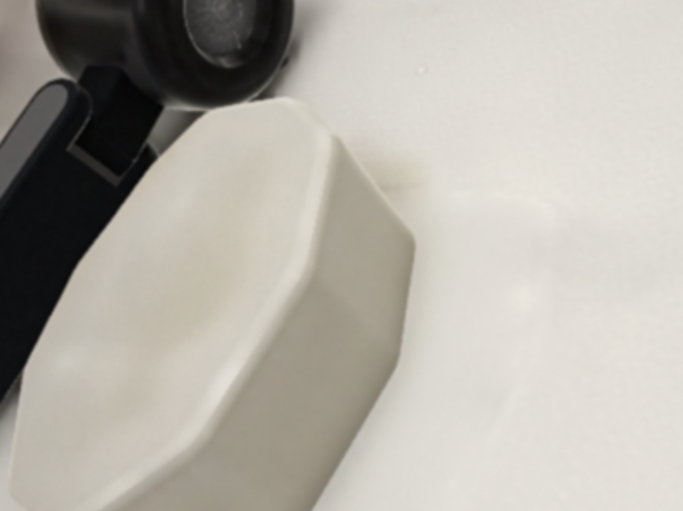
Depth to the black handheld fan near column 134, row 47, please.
0.288 m
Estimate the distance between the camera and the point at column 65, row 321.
0.246 m
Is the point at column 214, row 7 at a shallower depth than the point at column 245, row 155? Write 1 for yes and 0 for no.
0
